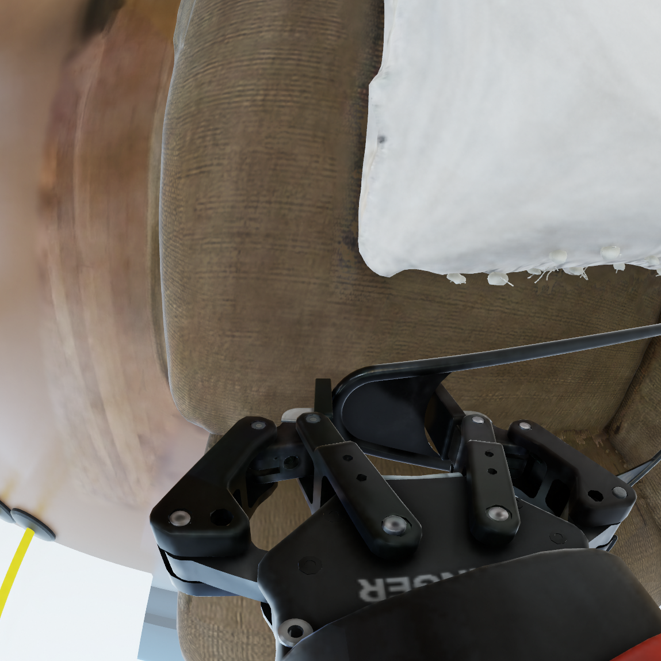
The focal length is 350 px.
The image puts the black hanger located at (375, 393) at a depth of 15 cm.
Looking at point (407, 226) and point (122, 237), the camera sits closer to point (407, 226).
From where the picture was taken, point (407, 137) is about 15 cm away.
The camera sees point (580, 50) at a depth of 9 cm.
